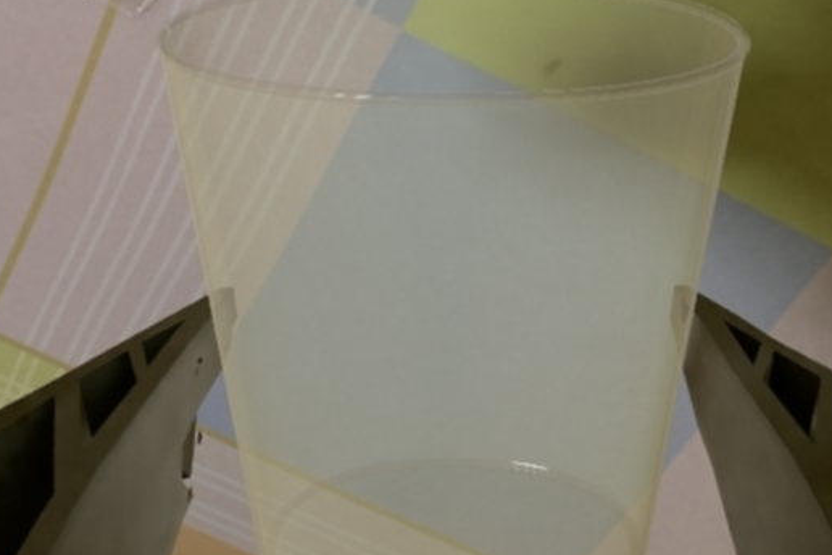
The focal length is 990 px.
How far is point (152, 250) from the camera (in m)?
0.321
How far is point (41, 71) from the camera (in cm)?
29.6
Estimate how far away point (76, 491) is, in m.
0.075
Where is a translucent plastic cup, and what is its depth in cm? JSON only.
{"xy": [434, 412], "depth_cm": 9.7}
